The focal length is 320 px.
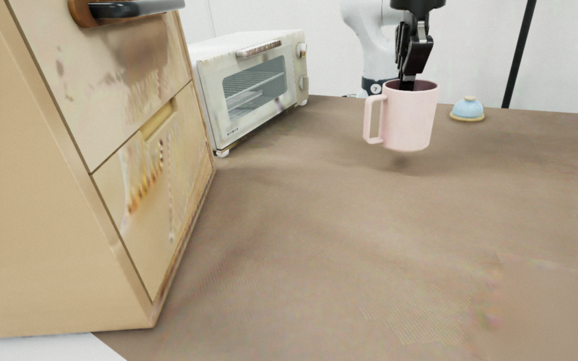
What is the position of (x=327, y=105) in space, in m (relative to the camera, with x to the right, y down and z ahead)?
(0.102, -0.202, 0.859)

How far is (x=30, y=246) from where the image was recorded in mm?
259

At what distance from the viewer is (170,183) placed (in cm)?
38.7

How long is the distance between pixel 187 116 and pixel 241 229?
0.18 meters

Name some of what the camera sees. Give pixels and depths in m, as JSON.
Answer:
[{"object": "blue desk bell", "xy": [464, 110], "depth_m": 0.667}, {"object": "pink cup", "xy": [410, 126], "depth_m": 0.467}]

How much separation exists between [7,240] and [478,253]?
17.80 inches

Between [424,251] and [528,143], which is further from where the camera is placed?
[528,143]

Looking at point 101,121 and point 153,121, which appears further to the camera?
point 153,121

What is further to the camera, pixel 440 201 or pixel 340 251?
pixel 440 201

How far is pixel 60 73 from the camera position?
222mm

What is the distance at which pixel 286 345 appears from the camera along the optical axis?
290 millimetres

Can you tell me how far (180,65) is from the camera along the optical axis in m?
0.46

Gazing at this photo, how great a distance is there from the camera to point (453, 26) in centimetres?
121.0

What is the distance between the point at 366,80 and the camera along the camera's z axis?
971 millimetres

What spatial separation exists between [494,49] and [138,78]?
1.30 meters

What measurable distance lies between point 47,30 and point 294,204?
343mm

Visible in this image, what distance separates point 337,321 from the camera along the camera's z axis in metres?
0.31

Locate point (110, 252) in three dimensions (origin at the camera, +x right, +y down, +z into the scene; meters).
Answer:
(-0.146, 0.059, 0.262)
